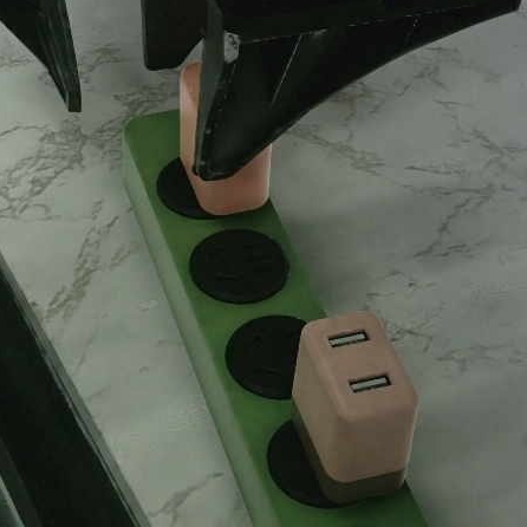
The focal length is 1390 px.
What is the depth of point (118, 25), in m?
0.666
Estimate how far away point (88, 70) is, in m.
0.642
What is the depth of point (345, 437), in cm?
41.2
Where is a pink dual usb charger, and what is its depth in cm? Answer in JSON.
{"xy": [347, 396], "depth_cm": 41.0}
